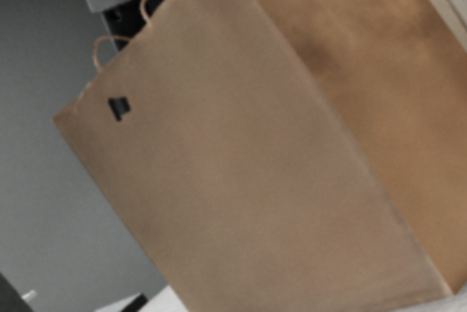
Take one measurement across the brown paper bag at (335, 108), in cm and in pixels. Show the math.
True size ≈ 31.5 cm
Edge pixels: (143, 249), (448, 26)
Size in the image = sqrt((448 - 143)^2 + (249 - 26)^2) = 378 px
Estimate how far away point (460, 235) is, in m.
0.47
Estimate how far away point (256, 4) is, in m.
0.43
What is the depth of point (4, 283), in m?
1.75
